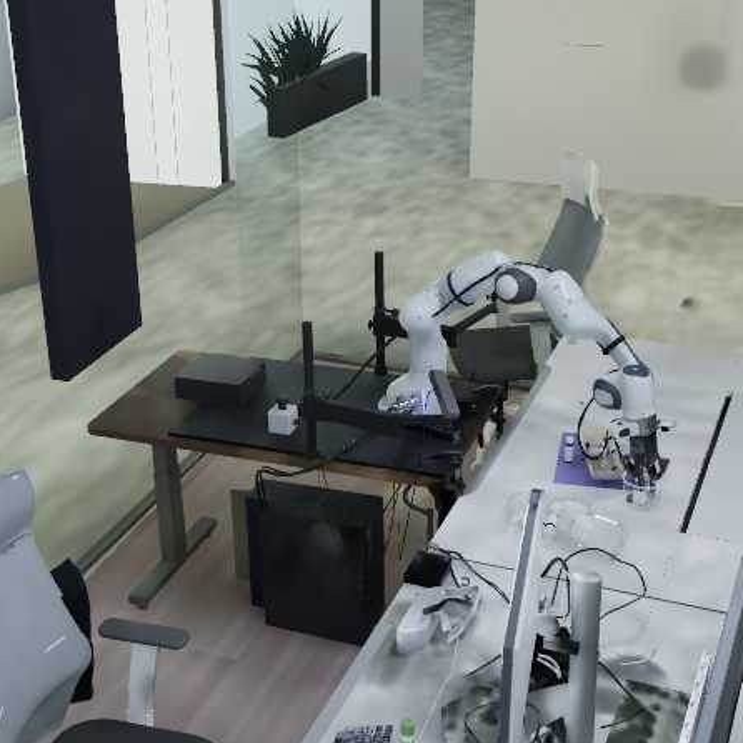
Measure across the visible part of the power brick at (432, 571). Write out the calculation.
True size ≈ 10.5 cm
Edges: (408, 565), (447, 575)
Apparent size = sqrt((447 - 408)^2 + (575 - 565)^2) = 40 px
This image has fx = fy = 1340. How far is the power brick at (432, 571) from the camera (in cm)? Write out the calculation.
Distance = focal length * true size / apparent size = 1340 * 10.5 / 40 = 351.8 cm
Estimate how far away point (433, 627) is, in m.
3.188
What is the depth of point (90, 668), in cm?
346.1
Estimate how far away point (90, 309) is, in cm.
450.2
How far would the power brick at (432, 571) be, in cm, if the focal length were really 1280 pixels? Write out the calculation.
Distance = focal length * true size / apparent size = 1280 * 10.5 / 40 = 336.0 cm
